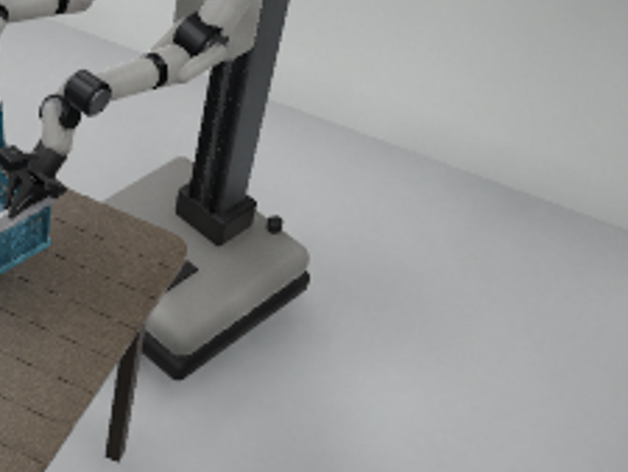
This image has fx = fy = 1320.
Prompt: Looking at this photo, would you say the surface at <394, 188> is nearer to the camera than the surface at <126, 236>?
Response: No

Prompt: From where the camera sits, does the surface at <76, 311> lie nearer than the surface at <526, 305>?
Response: Yes

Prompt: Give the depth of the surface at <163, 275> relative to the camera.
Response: 2.48 metres

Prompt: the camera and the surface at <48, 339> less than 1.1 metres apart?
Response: No

